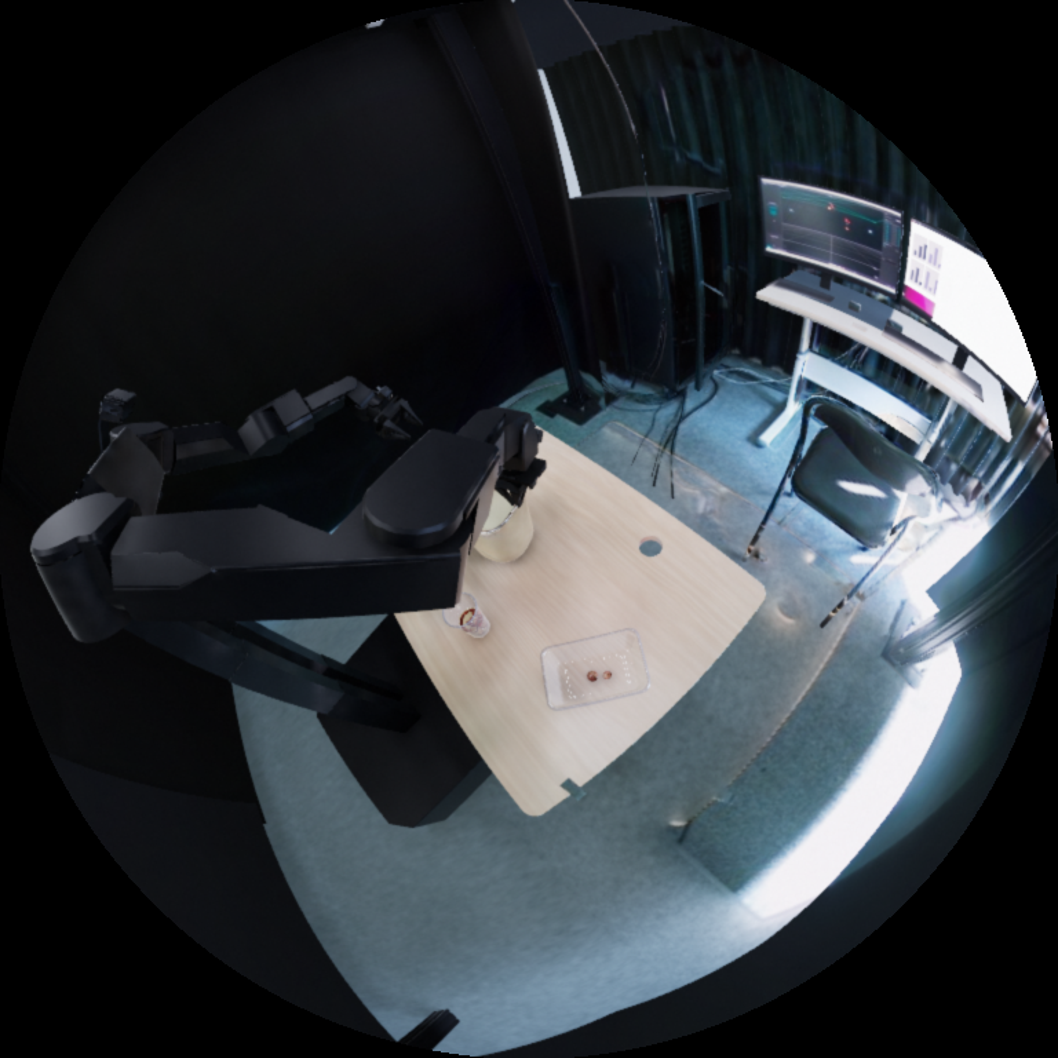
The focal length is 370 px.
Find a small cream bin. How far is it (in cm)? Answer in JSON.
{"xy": [493, 546], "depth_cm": 71.7}
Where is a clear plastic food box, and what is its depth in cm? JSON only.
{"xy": [557, 667], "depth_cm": 62.3}
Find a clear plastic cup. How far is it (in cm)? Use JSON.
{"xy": [463, 613], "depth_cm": 68.9}
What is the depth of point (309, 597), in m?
0.24
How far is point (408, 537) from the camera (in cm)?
25.0
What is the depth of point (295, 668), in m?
0.60
